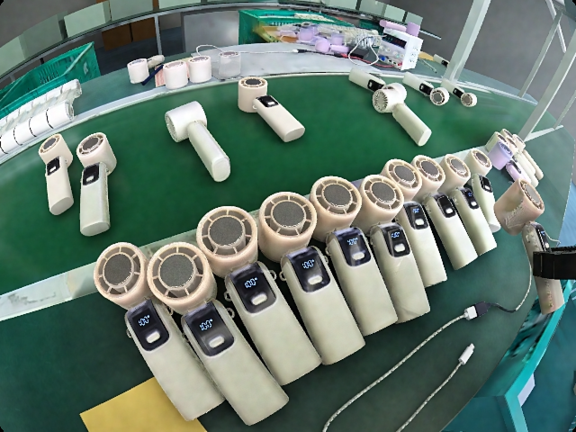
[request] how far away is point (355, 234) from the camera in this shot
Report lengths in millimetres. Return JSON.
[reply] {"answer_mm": 241}
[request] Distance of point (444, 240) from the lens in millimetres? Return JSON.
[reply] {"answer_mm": 279}
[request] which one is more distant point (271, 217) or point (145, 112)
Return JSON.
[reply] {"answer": "point (145, 112)"}
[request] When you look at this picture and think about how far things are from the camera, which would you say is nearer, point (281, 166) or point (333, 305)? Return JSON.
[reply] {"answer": "point (333, 305)"}
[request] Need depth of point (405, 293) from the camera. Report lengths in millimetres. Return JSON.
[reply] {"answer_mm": 219}
